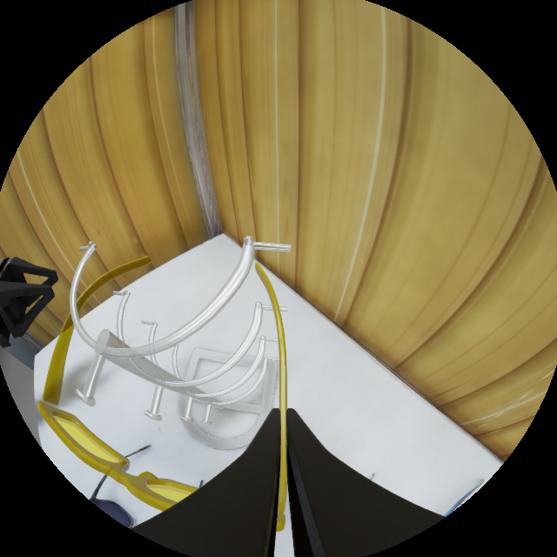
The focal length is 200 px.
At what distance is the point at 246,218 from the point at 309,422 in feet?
1.239

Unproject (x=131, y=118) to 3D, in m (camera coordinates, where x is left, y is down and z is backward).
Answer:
(0.305, -0.332, -0.242)

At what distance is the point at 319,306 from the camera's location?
34.8 centimetres

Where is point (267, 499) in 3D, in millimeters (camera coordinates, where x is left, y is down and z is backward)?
(2, 34, -18)

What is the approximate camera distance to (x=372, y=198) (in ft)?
0.566

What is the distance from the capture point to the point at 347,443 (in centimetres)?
19.3

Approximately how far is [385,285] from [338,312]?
4.47 inches

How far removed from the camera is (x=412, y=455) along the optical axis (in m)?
0.159

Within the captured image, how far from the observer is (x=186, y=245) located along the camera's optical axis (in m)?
0.532

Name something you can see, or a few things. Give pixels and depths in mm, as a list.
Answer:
- display rack (120,353): 61 mm
- yellow glasses (185,486): 54 mm

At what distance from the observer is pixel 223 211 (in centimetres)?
47.2

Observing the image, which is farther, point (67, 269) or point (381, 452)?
point (67, 269)

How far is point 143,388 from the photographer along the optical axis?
0.791 feet

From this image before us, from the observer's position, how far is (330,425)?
0.215 metres

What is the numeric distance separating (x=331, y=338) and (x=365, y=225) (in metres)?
0.191

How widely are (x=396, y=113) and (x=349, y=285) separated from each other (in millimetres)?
214

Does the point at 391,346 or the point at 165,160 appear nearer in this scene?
the point at 391,346

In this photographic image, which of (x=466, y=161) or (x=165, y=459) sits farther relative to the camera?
(x=165, y=459)
